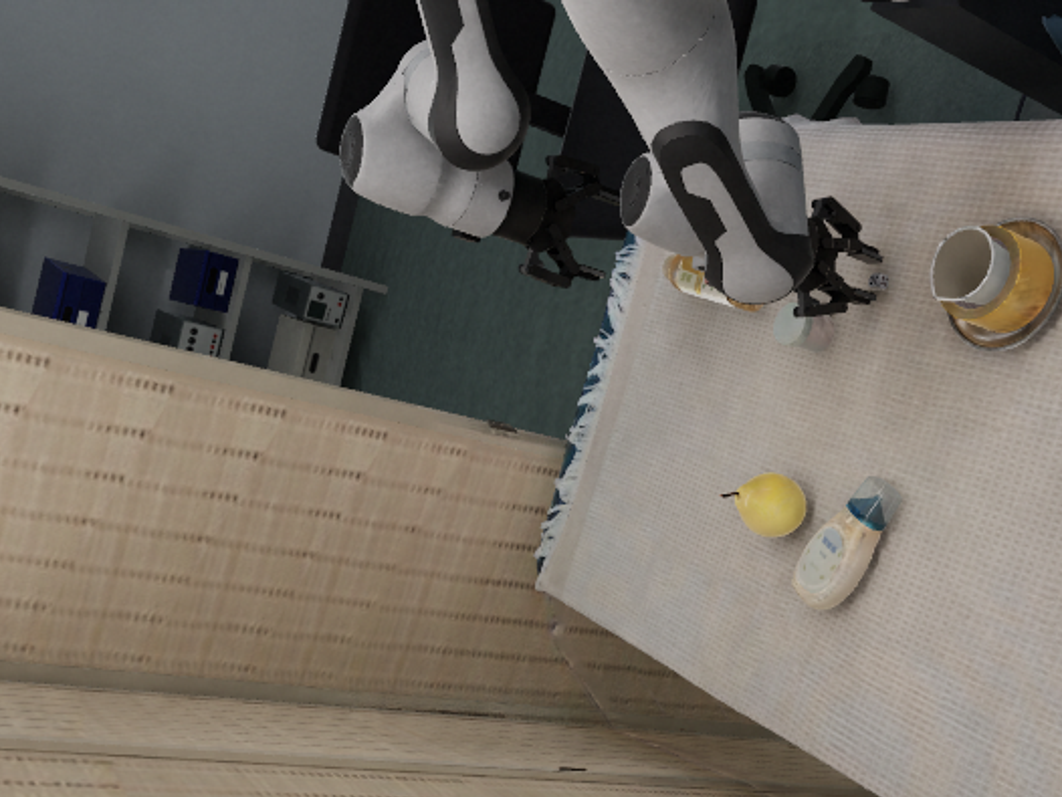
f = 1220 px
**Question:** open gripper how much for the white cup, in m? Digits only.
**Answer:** 0.08

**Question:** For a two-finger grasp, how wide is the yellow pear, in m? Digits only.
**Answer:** 0.07

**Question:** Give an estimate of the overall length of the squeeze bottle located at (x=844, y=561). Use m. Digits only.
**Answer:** 0.12

